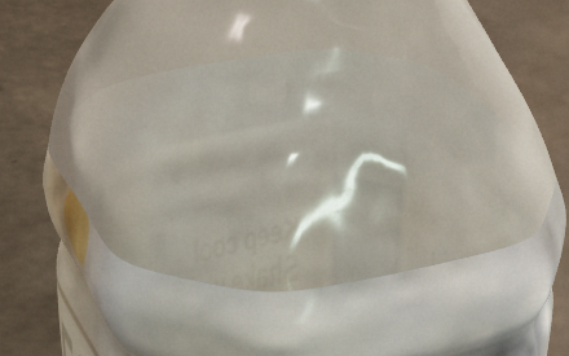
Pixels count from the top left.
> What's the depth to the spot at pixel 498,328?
Estimated at 13.5cm.
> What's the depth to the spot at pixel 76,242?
Estimated at 14.1cm.
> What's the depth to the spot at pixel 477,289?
Estimated at 13.0cm.
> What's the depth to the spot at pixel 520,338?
Estimated at 14.0cm.
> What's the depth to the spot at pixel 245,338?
Estimated at 12.4cm.
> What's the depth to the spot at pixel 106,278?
Estimated at 13.0cm.
